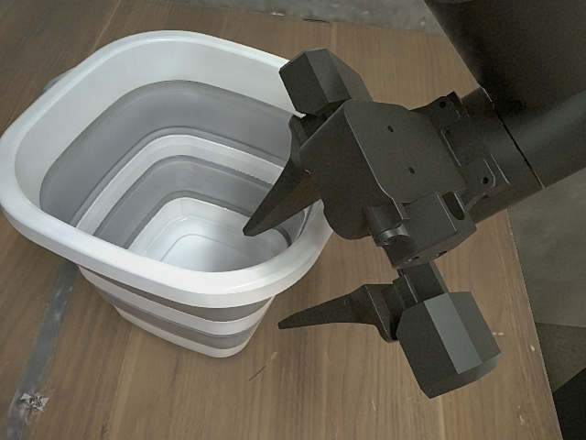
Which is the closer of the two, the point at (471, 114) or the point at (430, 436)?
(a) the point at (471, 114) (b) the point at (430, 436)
a
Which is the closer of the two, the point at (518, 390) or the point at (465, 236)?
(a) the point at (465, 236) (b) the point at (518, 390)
a
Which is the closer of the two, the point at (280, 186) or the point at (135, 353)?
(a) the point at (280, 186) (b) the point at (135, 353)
a
